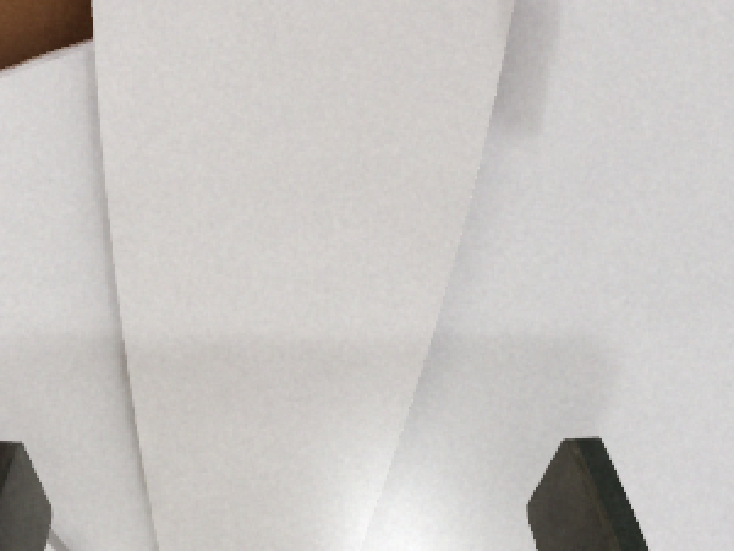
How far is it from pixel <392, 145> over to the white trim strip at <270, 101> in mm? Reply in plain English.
The direct distance between pixel <392, 145> and the white trim strip at <270, 101> works out to 18mm.
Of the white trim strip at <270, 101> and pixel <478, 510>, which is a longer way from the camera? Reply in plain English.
Of the pair the white trim strip at <270, 101> and pixel <478, 510>, the one farther out is pixel <478, 510>.
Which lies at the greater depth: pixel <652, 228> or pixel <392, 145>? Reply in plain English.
Out of pixel <652, 228> and pixel <392, 145>, the one further from the camera is pixel <652, 228>.
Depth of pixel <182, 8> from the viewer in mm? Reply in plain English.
Pixel <182, 8> has a depth from the camera of 69mm.
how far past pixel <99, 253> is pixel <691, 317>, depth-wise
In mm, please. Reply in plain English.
The depth of pixel <691, 317> minus the depth of pixel <99, 253> comes out to 26mm.
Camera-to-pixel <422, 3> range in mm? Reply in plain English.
The image puts pixel <422, 3> at a depth of 73mm.
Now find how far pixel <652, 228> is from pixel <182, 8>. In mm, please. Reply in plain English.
distance from pixel <182, 8> to pixel <652, 228> is roughly 87mm
